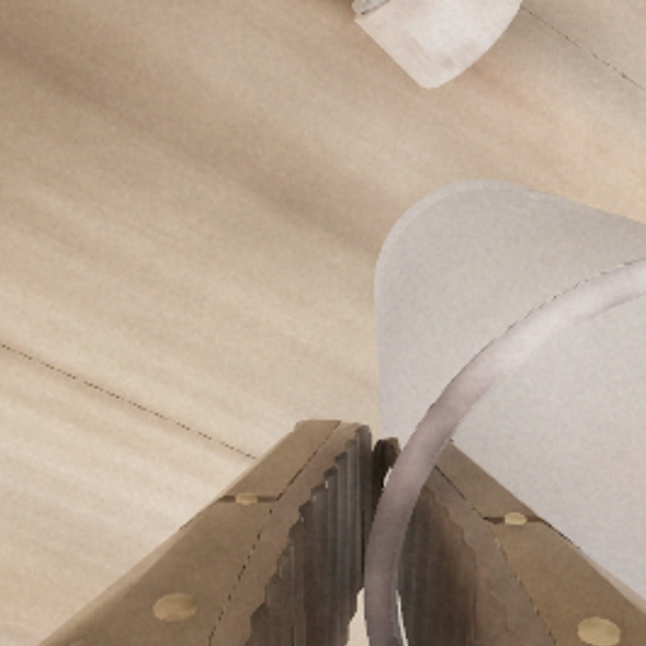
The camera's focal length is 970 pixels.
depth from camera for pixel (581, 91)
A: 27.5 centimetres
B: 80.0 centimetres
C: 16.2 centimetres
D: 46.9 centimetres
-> A
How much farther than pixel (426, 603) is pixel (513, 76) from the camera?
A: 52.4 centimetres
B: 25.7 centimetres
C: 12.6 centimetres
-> C
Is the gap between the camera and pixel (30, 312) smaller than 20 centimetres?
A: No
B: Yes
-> A
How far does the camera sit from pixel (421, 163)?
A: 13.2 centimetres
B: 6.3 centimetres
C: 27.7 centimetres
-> C
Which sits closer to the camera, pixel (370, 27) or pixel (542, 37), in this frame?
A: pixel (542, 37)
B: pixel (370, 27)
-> B
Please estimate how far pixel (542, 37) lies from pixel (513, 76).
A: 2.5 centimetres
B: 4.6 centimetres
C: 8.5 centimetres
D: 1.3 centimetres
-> D
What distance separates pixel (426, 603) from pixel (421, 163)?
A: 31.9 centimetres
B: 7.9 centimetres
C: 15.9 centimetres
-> C
